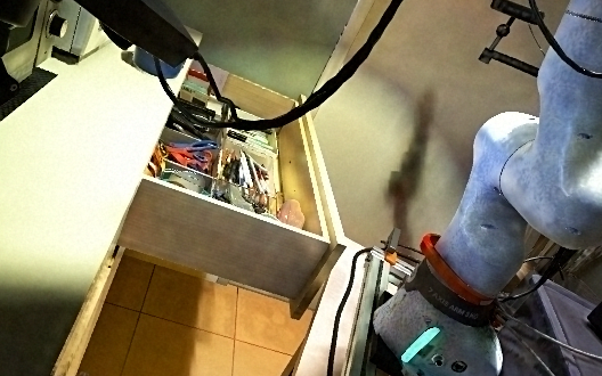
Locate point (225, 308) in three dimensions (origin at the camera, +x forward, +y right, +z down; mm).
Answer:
(1822, -302, 477)

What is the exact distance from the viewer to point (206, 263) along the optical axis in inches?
33.71

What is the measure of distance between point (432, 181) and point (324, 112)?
0.512 metres

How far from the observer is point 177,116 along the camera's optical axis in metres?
1.202

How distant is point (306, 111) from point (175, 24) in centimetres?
14.3

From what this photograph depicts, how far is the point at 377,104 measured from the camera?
5.261 ft

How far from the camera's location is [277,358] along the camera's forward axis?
5.688 feet

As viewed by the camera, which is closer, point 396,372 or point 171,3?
point 396,372

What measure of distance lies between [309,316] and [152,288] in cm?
68.9

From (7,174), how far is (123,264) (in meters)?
1.335

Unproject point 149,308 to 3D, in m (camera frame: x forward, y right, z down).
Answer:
(1.648, -0.547, 0.435)

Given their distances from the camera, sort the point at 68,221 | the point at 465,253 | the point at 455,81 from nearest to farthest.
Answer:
the point at 68,221 → the point at 465,253 → the point at 455,81

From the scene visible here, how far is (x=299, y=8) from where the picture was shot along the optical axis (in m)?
1.410

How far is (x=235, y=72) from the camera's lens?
1492mm

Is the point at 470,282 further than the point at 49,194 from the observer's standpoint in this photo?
Yes

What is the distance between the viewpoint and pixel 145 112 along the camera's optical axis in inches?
31.48

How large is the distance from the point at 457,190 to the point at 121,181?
4.823 feet

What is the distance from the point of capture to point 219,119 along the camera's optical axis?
1.318 m

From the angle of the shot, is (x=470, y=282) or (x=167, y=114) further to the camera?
(x=167, y=114)

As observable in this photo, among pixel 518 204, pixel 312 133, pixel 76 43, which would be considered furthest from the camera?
pixel 312 133

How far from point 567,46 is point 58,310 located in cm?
59.5

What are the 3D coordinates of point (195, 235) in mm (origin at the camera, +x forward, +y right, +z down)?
(822, -190, 85)

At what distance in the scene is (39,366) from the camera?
354 millimetres
